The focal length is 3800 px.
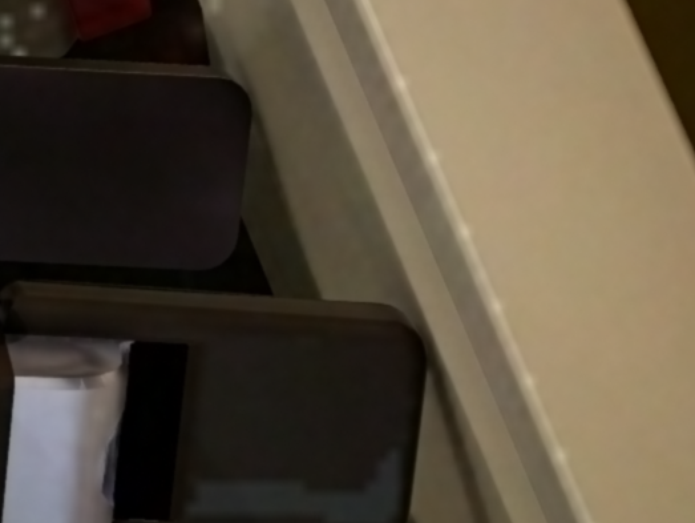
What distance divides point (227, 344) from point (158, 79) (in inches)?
3.65

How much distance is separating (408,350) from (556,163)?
0.161ft

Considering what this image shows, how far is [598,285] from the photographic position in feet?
0.938

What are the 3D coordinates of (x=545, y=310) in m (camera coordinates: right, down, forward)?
(0.015, 0.004, 0.285)

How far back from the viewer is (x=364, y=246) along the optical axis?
36.0cm

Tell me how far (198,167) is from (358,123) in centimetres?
8.9

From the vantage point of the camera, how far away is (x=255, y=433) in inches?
13.12

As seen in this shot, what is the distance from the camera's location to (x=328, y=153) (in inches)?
14.15

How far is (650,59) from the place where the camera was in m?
0.291

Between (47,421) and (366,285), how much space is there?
0.065 meters

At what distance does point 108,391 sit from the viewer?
0.318 meters

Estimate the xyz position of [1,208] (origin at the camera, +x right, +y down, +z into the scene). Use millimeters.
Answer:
(-38, -6, 419)

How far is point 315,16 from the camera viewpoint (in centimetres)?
33.7

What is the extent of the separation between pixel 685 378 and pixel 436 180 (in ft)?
0.079

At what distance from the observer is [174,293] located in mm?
334

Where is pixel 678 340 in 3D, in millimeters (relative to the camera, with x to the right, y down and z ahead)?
(25, 6, 285)

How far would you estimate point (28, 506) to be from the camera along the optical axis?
0.318m
